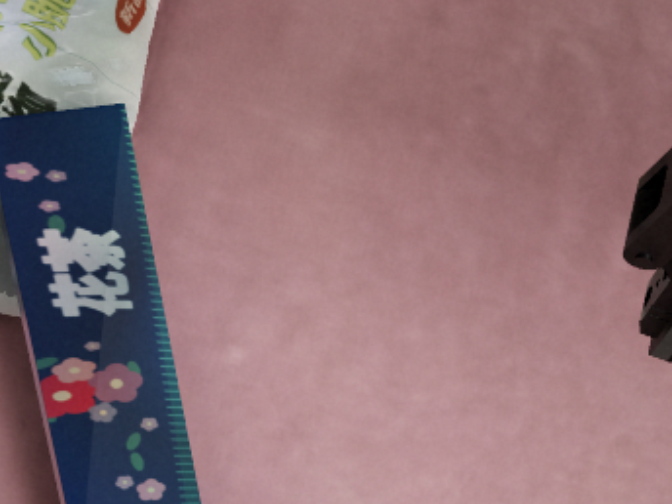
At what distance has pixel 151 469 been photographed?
1.742 metres

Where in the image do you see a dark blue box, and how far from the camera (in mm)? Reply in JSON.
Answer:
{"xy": [108, 276], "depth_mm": 1761}

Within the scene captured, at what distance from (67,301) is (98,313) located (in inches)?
0.44

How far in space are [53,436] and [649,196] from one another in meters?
0.362

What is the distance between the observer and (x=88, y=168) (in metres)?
1.775

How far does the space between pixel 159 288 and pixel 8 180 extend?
63 millimetres

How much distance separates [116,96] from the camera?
5.998 feet

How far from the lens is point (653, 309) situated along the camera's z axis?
4.773 feet

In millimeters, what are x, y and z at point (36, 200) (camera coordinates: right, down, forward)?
(-101, -18, 1766)

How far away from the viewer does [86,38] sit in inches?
72.03

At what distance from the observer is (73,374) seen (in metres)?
1.745

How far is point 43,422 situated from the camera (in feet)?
5.790

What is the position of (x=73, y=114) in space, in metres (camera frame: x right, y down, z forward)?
(-0.090, -0.047, 1.782)

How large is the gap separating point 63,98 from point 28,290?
95 millimetres

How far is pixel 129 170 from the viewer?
5.836 ft
